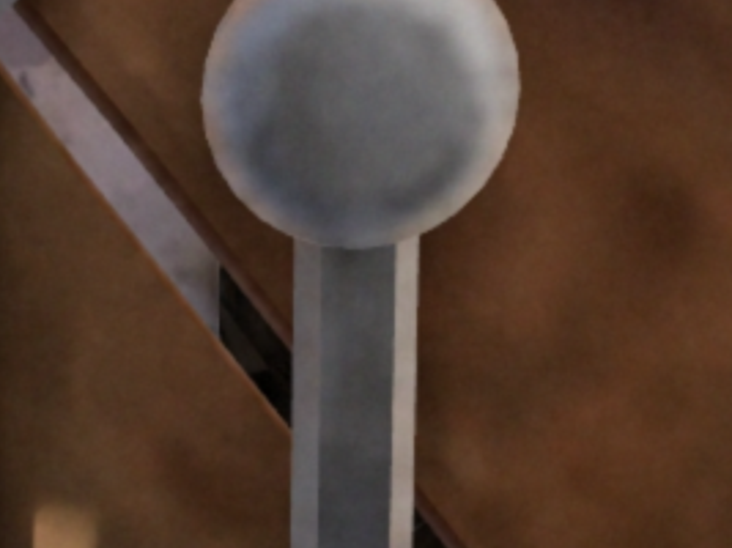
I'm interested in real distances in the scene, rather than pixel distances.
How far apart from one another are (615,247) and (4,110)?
0.056 meters

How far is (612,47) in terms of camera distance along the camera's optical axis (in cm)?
13.7

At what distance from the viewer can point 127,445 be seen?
0.131m

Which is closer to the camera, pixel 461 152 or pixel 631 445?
pixel 461 152

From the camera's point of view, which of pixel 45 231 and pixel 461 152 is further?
pixel 45 231

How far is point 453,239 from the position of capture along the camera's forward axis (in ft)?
0.446

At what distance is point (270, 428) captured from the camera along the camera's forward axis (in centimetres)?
13.4

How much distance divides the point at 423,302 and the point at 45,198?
0.035 meters

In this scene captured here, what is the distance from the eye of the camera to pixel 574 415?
14.2 cm

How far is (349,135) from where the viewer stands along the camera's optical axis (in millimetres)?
96

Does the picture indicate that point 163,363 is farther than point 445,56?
Yes

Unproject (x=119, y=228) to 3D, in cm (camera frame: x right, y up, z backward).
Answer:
(-2.1, 0.4, -12.8)

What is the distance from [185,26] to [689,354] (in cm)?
5.6

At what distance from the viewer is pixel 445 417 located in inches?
5.45

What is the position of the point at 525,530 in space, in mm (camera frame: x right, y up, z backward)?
(15, -24, -142)

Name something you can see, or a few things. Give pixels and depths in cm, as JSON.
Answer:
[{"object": "silver ratchet wrench", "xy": [374, 157], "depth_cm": 9.7}]

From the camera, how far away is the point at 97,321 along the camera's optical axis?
0.423ft

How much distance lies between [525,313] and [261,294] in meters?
0.024
